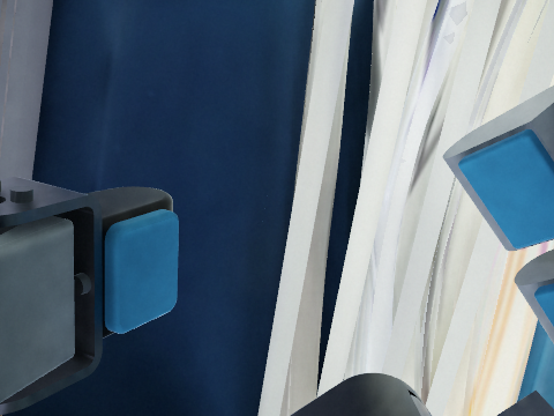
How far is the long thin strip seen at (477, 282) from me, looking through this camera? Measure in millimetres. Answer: 373
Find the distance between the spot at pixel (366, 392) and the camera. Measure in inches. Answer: 2.6
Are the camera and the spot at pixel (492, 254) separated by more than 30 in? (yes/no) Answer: No.
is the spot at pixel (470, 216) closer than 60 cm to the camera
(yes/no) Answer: Yes.
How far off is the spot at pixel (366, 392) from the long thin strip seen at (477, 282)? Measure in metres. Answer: 0.319
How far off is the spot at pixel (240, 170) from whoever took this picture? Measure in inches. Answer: 16.2
